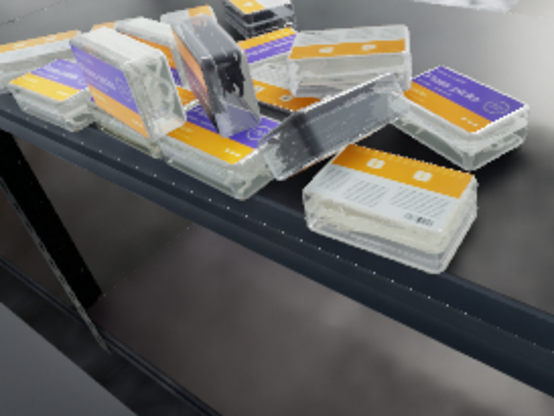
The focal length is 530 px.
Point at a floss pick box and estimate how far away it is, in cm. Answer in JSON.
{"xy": [356, 208], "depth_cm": 28.2}
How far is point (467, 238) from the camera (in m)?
0.296
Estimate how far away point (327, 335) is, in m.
0.821
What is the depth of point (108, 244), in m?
1.051
